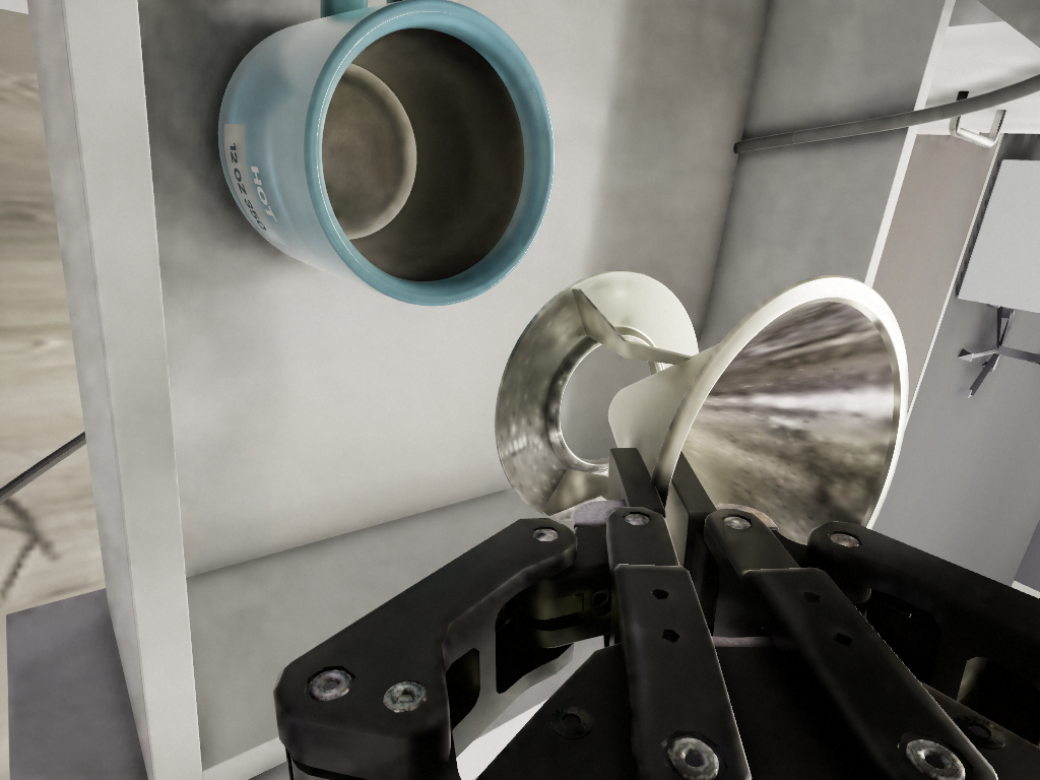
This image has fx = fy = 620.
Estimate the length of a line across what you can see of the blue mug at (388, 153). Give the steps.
Real size: about 10.7 cm
Endpoints: (219, 153), (555, 153)
Size in the image = 555 - 219 = 336 px
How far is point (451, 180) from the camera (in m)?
0.233
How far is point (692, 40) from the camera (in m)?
0.336
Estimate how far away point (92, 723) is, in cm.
20.4
